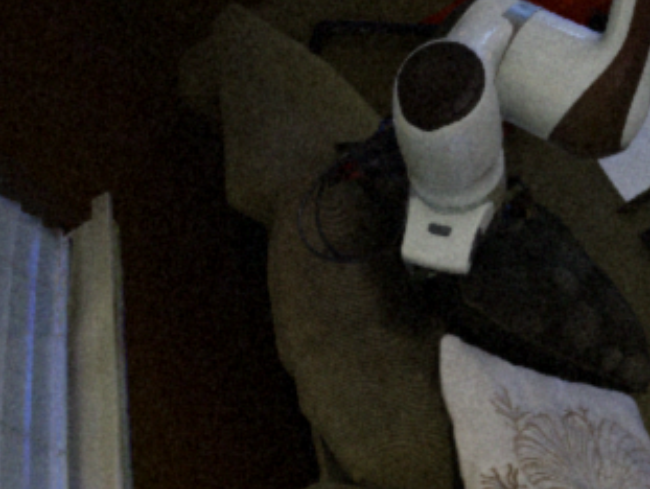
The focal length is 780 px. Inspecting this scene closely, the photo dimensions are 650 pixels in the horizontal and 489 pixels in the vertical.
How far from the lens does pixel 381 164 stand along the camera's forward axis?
76.9cm

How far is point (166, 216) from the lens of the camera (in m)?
1.710

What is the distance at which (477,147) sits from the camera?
60.6 cm

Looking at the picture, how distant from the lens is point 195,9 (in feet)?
8.007

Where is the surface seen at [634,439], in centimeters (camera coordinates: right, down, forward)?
(43.9, 27.7, 106.5)

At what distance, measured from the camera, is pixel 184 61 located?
73.02 inches

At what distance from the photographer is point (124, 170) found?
5.422 feet

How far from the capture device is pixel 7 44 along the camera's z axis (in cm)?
150.7

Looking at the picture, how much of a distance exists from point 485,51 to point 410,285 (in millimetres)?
644

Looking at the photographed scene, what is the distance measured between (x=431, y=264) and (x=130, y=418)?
693 mm

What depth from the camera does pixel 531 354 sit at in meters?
1.091

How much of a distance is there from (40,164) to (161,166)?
462mm

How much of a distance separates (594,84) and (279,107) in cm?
87.8

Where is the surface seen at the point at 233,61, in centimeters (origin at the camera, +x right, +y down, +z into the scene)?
(-16.9, -34.3, 151.3)

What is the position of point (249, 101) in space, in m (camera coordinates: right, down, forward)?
(-0.129, -0.251, 1.413)

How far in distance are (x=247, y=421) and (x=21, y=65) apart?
78.2 centimetres

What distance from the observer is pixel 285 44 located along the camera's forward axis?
1.610 m

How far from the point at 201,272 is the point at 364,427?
82.9 centimetres
